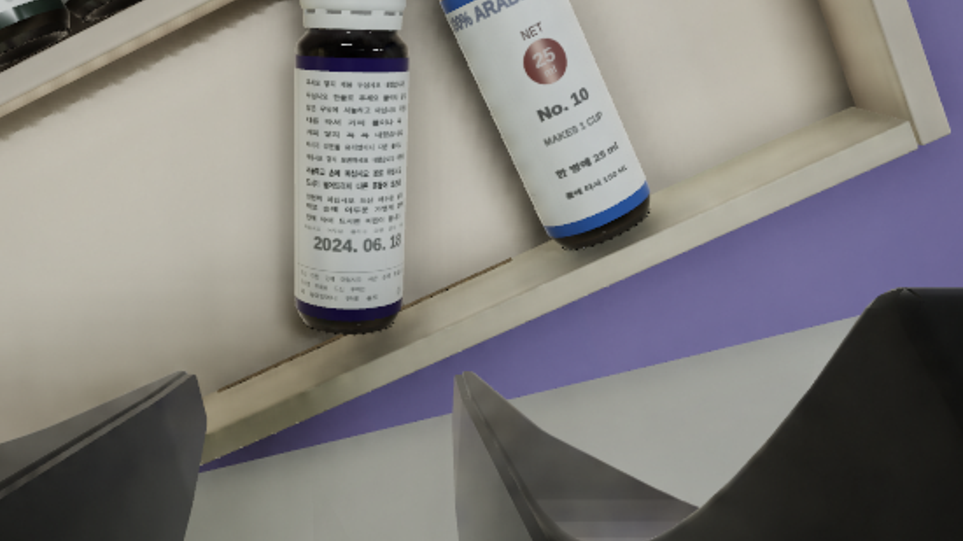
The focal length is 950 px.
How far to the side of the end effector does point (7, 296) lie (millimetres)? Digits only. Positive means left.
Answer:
85
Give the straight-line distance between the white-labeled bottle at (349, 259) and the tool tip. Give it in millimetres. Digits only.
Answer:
68
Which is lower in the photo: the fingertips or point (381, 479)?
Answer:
point (381, 479)
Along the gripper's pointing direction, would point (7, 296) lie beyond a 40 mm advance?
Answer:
yes
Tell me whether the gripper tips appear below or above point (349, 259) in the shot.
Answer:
below
